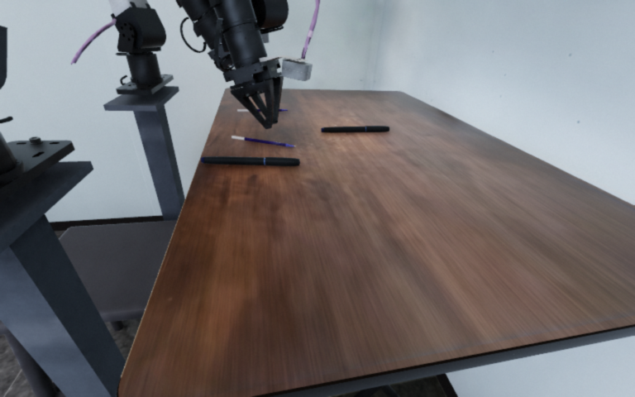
What's the as-the-crow-flies distance from the spot at <127, 170> to the black pen barrel at <331, 129> in mm? Format: JSON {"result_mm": 1152}
Can you estimate how far the spot at <422, 268> is from the spot at <603, 70> in mm? Format: JSON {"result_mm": 452}
What depth does the camera see the black pen barrel at <331, 129> at in mm? Format: JSON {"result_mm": 585}
what depth is the spot at <237, 160> at
Use mm. Format: JSON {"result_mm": 432}
I want the one farther from the camera, the spot at <295, 4> or the spot at <422, 268>. Format: JSON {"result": "spot at <295, 4>"}
Tell which is farther away: the spot at <127, 170> or the spot at <603, 70>. Format: JSON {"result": "spot at <127, 170>"}
what is distance of the spot at <237, 225> to the camera
Use mm. Format: JSON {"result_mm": 313}
Camera-to-spot at <331, 65> range in mm? Format: JSON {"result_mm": 1233}
